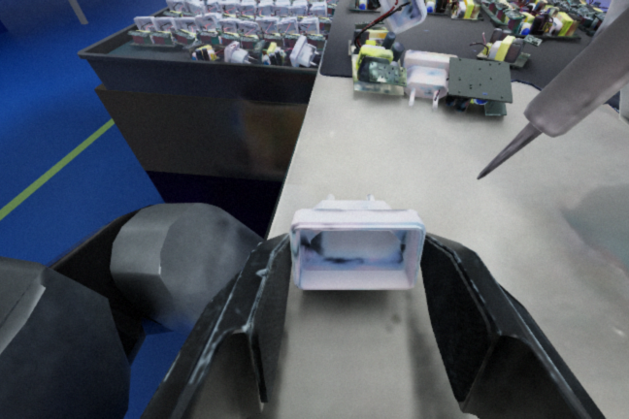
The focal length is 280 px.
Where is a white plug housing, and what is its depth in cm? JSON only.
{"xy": [354, 245], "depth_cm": 11.0}
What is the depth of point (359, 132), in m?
0.20
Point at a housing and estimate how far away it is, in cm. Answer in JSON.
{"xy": [228, 52], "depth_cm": 45.7}
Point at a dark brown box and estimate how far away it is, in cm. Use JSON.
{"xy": [162, 133], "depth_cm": 56.6}
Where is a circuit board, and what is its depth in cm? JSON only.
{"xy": [481, 76], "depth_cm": 21.5}
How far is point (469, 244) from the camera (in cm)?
13.9
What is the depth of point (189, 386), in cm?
4.2
